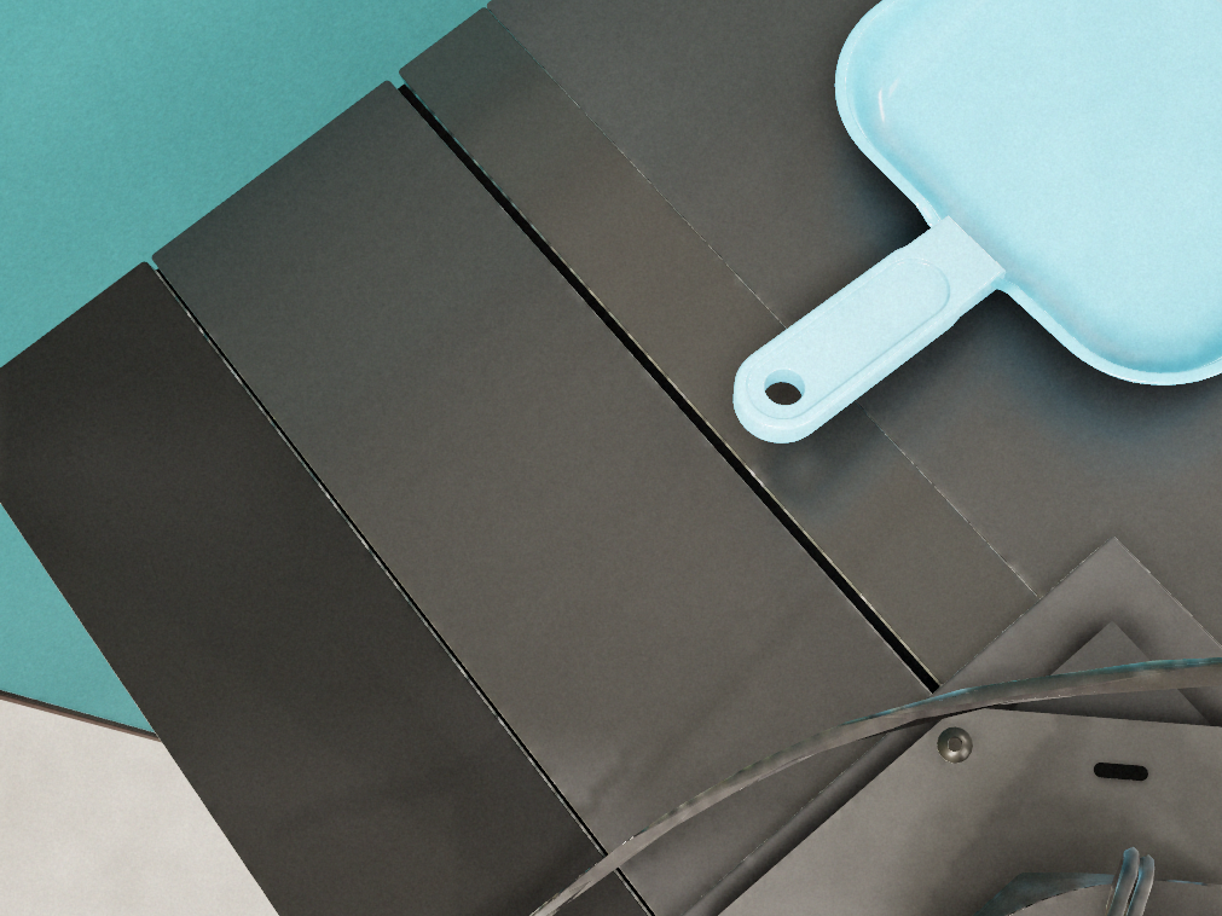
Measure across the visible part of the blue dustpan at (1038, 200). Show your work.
True size ≈ 13.9 cm
Endpoints: (877, 3), (1186, 382)
Size in pixels = √((1186 - 877)² + (382 - 3)²) = 489 px
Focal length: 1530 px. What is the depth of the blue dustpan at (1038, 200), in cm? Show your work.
Distance = focal length × true size / size in pixels = 1530 × 13.9 / 489 = 43.5 cm
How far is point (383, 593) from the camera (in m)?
0.425
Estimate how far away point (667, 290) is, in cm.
44.8
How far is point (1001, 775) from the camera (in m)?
0.374
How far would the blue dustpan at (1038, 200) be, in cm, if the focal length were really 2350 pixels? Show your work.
Distance = focal length × true size / size in pixels = 2350 × 13.9 / 489 = 66.8 cm
